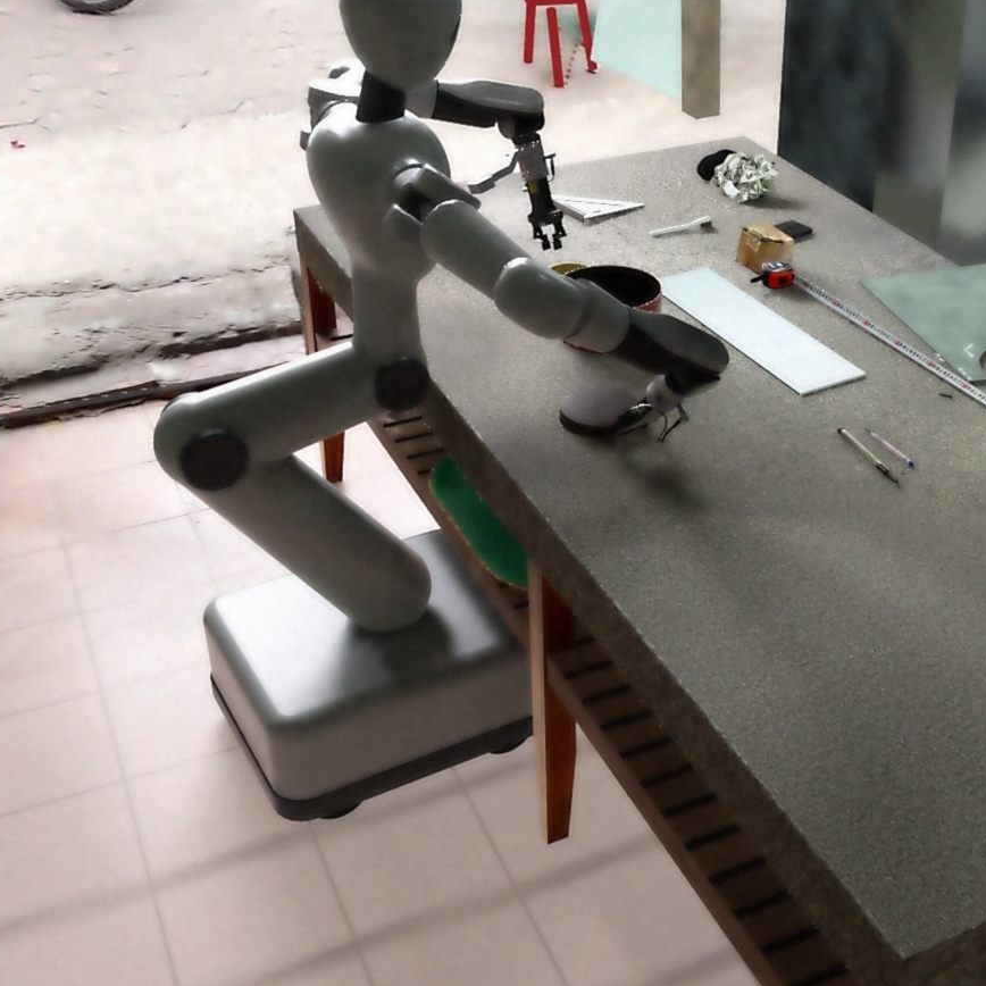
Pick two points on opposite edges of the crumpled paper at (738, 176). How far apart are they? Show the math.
True size ≈ 14.6 cm
Opposite edges: (714, 175), (773, 179)
Size in pixels = √((773 - 714)² + (179 - 175)²) = 59 px
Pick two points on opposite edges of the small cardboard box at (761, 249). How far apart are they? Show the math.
True size ≈ 12.3 cm
Opposite edges: (738, 246), (792, 253)
Size in pixels = √((792 - 738)² + (253 - 246)²) = 54 px
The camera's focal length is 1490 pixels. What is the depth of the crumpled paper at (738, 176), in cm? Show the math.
Depth = focal length · true size / size in pixels = 1490 · 14.6 / 59 = 368.7 cm
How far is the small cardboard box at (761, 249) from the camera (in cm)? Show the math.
Depth = focal length · true size / size in pixels = 1490 · 12.3 / 54 = 339.4 cm
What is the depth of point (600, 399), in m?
2.663
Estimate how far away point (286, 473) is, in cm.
260.0
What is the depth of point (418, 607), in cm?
286.1
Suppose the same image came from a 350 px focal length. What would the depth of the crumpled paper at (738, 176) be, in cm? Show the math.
Depth = focal length · true size / size in pixels = 350 · 14.6 / 59 = 86.6 cm
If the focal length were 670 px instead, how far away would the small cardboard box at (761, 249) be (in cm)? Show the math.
Depth = focal length · true size / size in pixels = 670 · 12.3 / 54 = 152.6 cm
